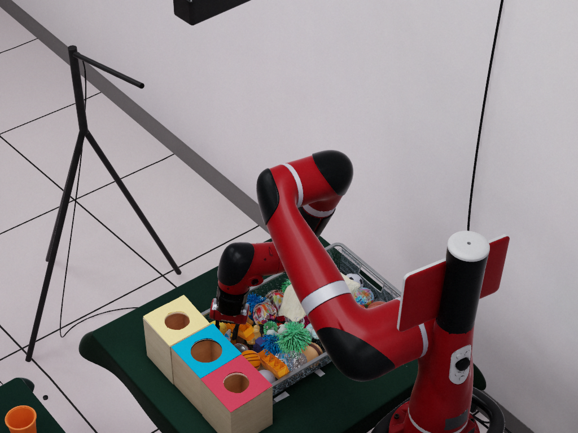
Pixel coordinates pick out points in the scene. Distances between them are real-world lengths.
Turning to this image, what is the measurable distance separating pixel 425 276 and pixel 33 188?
9.331 feet

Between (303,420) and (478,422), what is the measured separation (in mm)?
1119

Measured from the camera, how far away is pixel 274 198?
2.351 metres

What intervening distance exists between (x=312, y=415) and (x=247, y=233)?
1705 mm

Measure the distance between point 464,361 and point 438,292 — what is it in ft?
0.605

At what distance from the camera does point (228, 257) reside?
272.1cm

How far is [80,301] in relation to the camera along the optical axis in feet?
13.503

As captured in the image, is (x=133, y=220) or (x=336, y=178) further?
(x=133, y=220)

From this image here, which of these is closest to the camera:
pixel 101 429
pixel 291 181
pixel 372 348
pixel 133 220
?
pixel 372 348

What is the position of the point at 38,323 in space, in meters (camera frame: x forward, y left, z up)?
(3.812, 0.876, -0.376)

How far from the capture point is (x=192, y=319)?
9.304 feet

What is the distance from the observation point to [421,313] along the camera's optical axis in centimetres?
220.1

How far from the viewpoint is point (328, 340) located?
88.87 inches

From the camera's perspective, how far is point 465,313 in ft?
7.167

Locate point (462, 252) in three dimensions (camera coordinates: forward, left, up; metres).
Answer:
(2.089, -0.333, -0.069)

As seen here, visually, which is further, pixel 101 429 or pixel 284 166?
pixel 101 429

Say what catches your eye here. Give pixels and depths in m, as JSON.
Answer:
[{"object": "green spiky ball", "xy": [296, 335], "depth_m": 2.864}, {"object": "orange cup", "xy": [16, 424], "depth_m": 2.691}, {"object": "grey mesh bin", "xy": [367, 266], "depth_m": 3.103}, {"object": "orange block", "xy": [271, 363], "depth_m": 2.840}, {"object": "blue spiky ball", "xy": [271, 334], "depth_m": 2.901}, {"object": "wooden box", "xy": [187, 365], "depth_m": 2.727}]

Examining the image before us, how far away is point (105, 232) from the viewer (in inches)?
173.90
